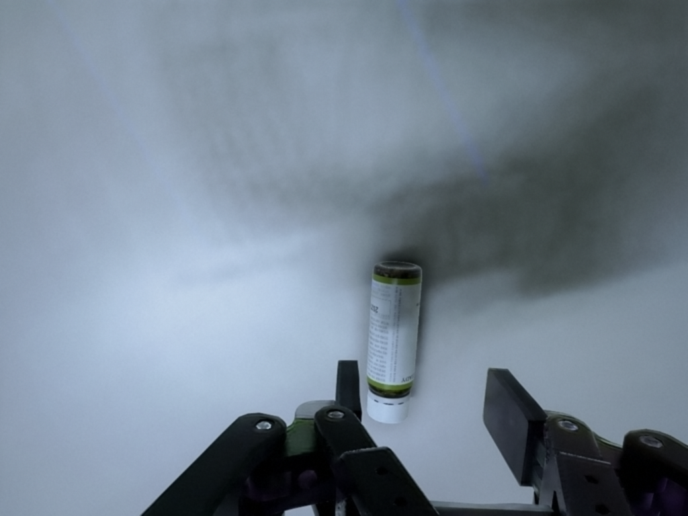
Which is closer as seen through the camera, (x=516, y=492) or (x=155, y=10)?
(x=155, y=10)

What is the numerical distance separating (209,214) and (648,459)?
0.20 meters

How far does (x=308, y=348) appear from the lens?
0.24m

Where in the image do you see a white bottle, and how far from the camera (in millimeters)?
(396, 360), 216 millimeters

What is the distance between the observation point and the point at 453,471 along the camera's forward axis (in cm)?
25.4

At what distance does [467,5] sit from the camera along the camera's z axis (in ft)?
0.69

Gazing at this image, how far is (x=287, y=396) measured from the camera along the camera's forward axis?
245mm

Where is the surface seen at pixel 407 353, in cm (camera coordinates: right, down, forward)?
(3.1, 4.6, 21.7)

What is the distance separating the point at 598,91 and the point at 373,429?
0.21 m

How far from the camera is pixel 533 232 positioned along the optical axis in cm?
23.1

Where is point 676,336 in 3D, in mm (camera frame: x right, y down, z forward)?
(178, 42, 241)

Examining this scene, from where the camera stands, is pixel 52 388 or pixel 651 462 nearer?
pixel 651 462

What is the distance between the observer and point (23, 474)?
0.25 metres

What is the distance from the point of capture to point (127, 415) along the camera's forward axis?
246 millimetres

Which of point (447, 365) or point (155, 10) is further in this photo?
point (447, 365)

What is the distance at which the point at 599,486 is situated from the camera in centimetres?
9.0

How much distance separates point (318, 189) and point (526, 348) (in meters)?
0.14

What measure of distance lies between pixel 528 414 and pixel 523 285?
115 millimetres
